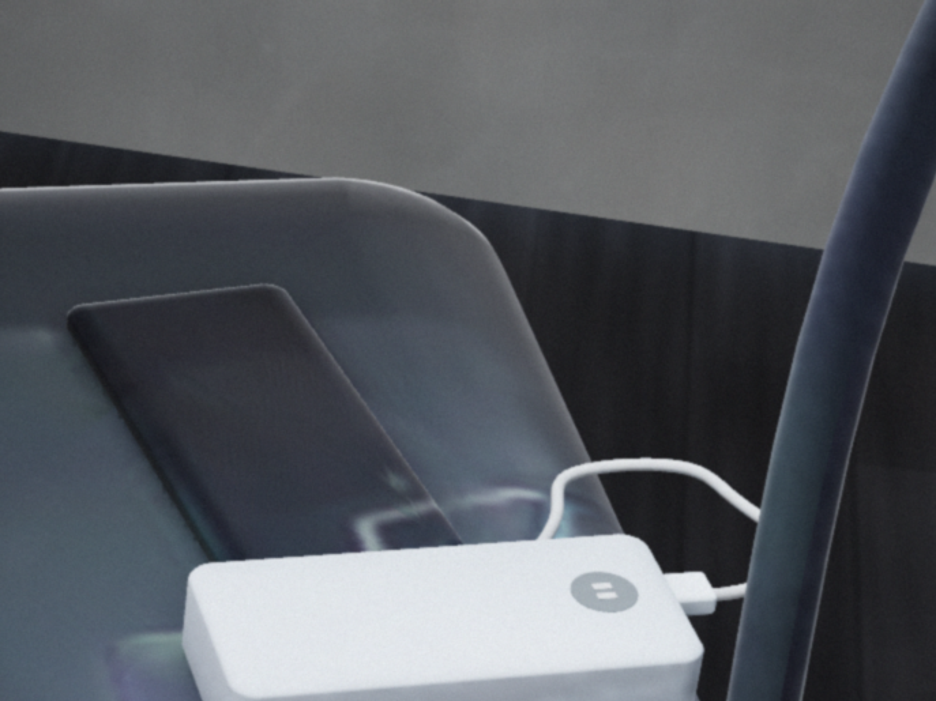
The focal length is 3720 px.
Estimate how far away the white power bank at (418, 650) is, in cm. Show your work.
Physical size ~ 15.1 cm
Edges: (190, 667), (694, 631)
Apparent size = sqrt((694 - 190)**2 + (667 - 631)**2) = 505 px
Distance from the camera = focal length * physical size / apparent size = 3720 * 15.1 / 505 = 111.2 cm
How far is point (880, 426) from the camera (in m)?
2.105
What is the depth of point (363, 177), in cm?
225.4
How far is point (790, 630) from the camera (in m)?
1.070
